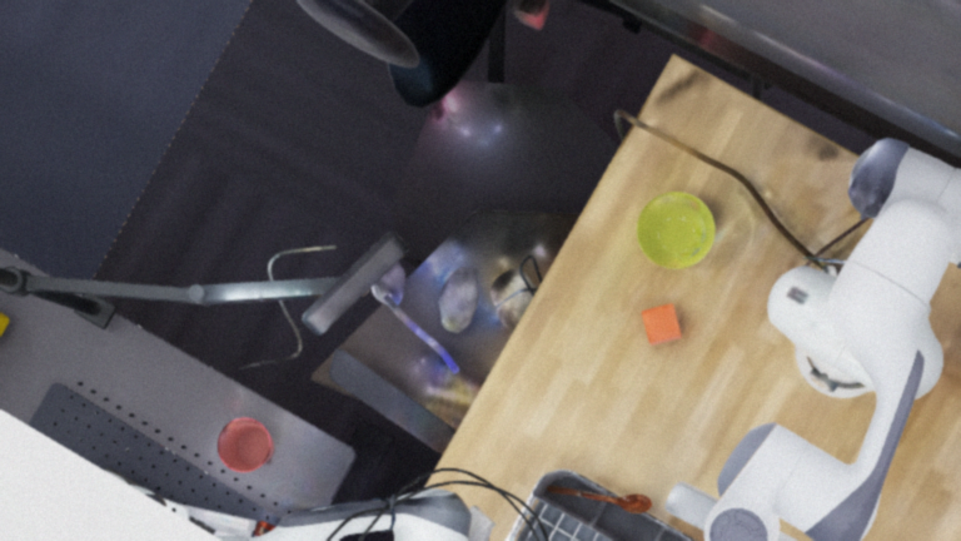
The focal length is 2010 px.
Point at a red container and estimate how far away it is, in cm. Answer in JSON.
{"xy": [240, 453], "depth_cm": 322.4}
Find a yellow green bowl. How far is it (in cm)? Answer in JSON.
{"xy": [663, 228], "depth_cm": 319.1}
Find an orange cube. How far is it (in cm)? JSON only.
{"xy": [667, 329], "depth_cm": 312.0}
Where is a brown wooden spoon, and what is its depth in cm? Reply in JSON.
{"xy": [646, 504], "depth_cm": 293.8}
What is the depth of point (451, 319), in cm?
337.0
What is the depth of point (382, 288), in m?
3.35
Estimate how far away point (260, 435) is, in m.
3.22
